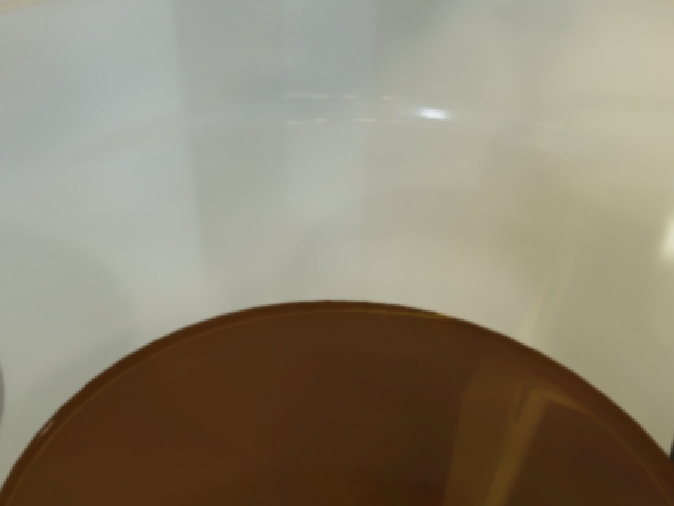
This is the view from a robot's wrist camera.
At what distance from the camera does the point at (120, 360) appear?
Approx. 3.9 inches.

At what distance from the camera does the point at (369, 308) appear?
Approx. 4.3 inches.

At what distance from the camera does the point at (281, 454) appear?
Approx. 3.5 inches.

